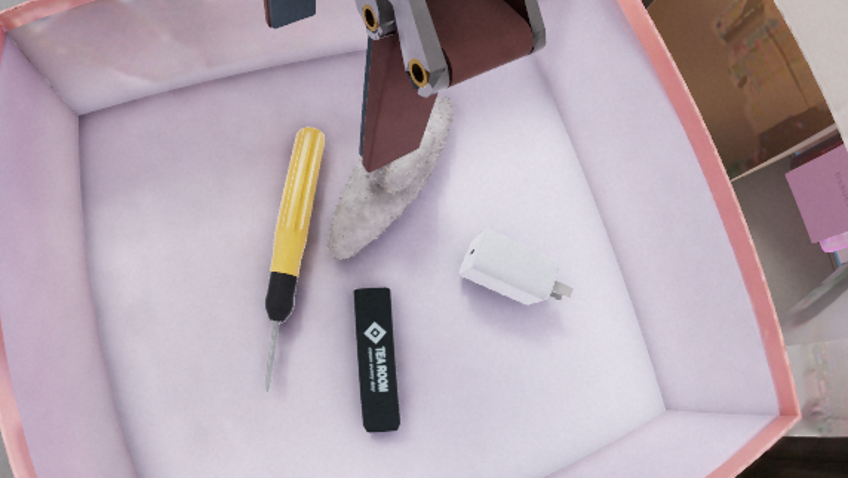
> From the image, estimate how long the small white charger seen at (487, 266) really is.
A) 113 millimetres
B) 64 millimetres
B
> Can you estimate how far the black rectangular bar seen at (368, 340) is from the small white charger seen at (487, 266)?
A) 20 millimetres
B) 75 millimetres
C) 10 millimetres
D) 39 millimetres
B
